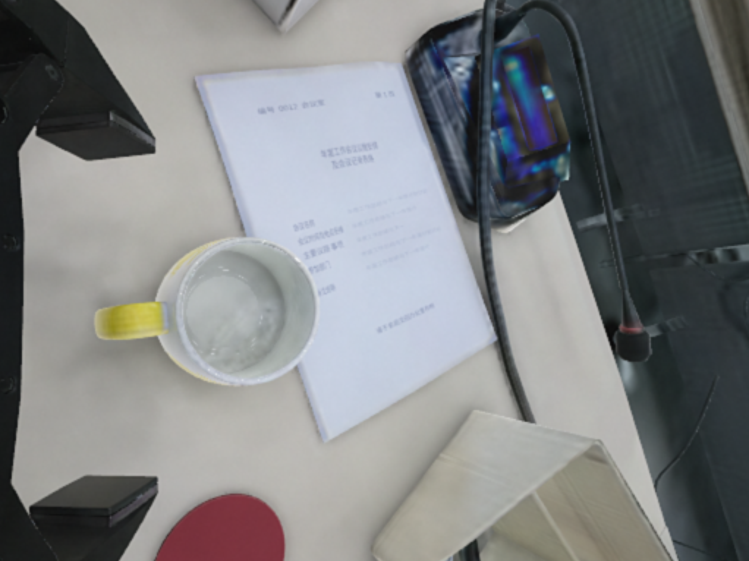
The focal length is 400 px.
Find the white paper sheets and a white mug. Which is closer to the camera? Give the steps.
White paper sheets: at (304, 158), depth ≈ 34.0 cm
White mug: at (268, 303), depth ≈ 30.7 cm
Compare the depths: 30.7 < 34.0
Closer to the camera: white mug
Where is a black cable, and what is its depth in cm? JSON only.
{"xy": [484, 134], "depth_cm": 38.6}
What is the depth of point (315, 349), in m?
0.328
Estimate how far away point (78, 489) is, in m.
0.123
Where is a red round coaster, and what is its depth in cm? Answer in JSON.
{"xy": [236, 535], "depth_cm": 28.5}
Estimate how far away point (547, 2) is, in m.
0.343
